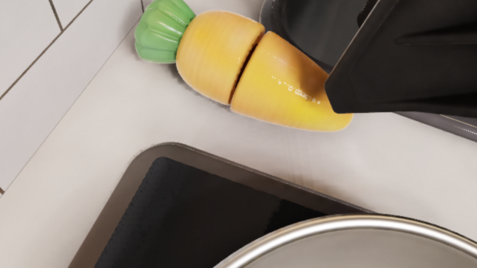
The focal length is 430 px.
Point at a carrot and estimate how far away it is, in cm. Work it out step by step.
Position in the image: (290, 89)
Edges: (285, 126), (308, 57)
Size in the image = sqrt((308 - 285)**2 + (126 - 57)**2) = 73 px
Physical size ~ 2.9 cm
Depth = focal length * physical size / size in the image = 430 * 2.9 / 73 = 17.1 cm
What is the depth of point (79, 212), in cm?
15.1
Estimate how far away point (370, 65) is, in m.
0.129
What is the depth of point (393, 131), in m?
0.193
